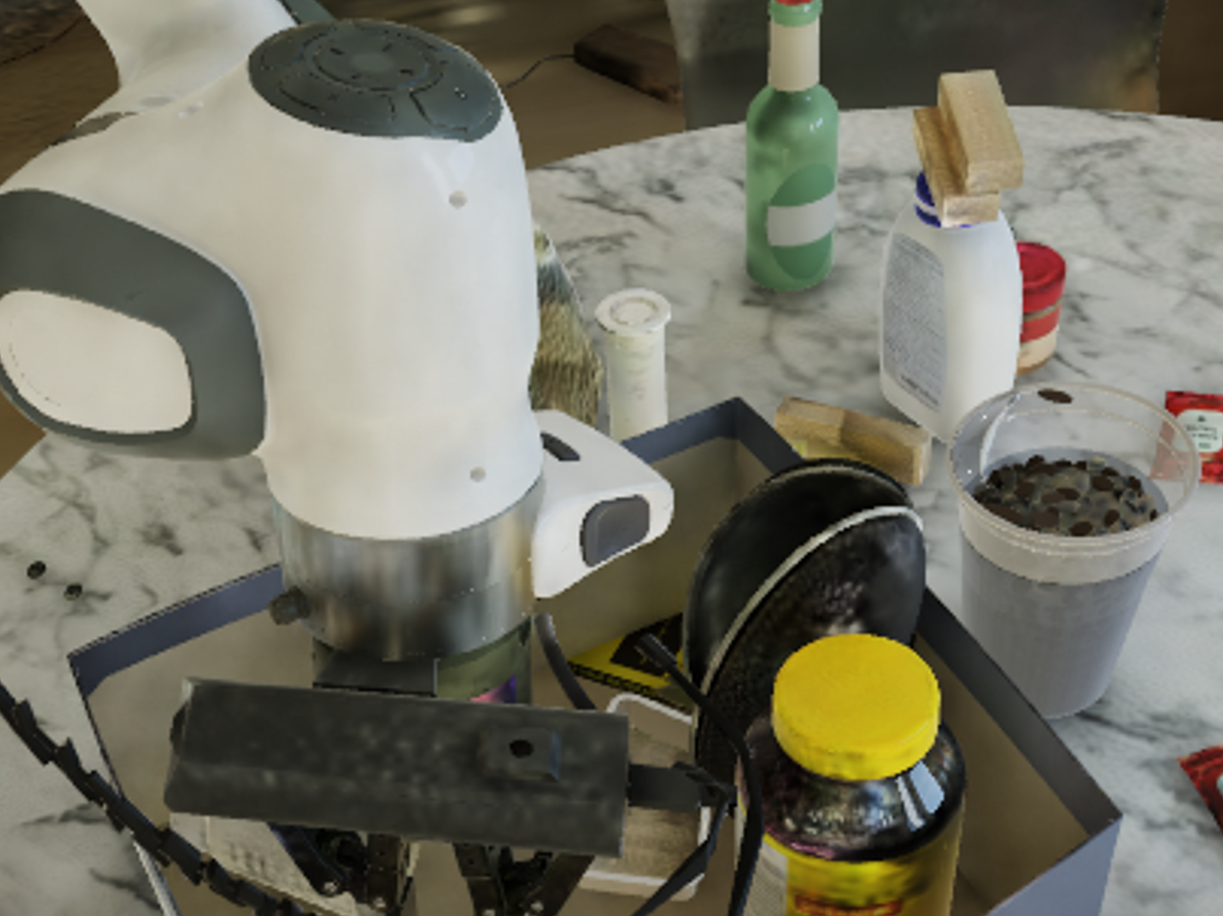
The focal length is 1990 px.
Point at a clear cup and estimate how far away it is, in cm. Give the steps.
Pixel: (1012, 596)
Opposite edges: (959, 496), (1146, 581)
Span in pixels = sqrt((1146 - 959)**2 + (581 - 496)**2) = 205 px
True span ~ 8.5 cm
Distance = focal length * true span / span in pixels = 1990 * 8.5 / 205 = 82.5 cm
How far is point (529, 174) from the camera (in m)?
1.191
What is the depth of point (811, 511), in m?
0.783
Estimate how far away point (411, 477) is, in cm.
58.9
